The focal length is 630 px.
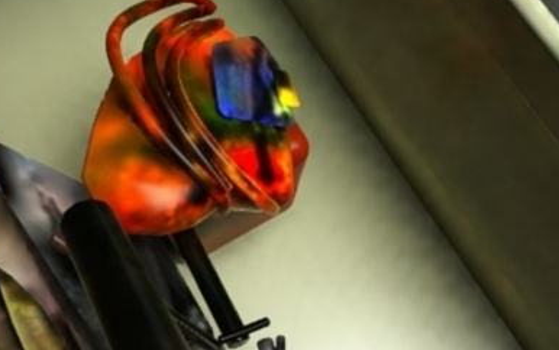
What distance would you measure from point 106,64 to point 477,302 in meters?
0.258

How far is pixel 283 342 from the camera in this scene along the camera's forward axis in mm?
251

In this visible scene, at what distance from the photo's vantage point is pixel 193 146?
23.2cm

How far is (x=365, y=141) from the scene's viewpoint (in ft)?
1.251

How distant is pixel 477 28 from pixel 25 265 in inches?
8.03

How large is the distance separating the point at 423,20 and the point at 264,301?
0.536ft

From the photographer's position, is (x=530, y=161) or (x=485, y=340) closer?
(x=530, y=161)

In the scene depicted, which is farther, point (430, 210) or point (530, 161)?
point (430, 210)

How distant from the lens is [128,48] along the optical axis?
1.286ft

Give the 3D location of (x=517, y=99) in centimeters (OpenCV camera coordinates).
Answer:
(9.1, -2.8, 25.3)

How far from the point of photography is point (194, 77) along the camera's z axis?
0.258m

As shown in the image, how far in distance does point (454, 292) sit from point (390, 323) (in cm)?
4.0

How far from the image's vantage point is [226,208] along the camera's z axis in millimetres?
245

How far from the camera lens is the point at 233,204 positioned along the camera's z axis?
25.9cm

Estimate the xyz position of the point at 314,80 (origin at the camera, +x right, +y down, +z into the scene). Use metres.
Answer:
(0.021, -0.057, 0.393)

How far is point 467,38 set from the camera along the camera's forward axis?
10.35 inches

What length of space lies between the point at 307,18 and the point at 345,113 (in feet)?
0.201

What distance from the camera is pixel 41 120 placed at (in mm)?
371

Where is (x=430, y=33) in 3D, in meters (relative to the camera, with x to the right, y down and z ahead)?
(0.065, -0.060, 0.284)

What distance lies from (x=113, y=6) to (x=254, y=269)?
190 mm
